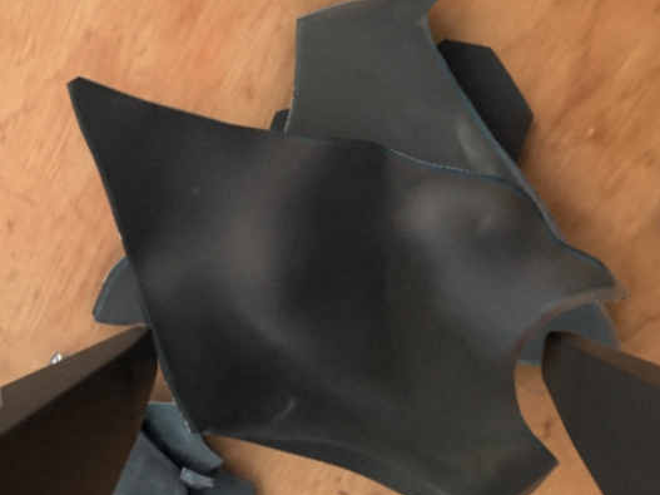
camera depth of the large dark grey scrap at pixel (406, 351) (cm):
11.5
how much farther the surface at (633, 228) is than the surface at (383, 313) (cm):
2.7
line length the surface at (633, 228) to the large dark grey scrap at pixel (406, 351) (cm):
7.2
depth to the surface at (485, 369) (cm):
11.4
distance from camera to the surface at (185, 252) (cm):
10.0
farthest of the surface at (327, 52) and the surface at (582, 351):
surface at (327, 52)
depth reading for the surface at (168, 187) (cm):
9.7
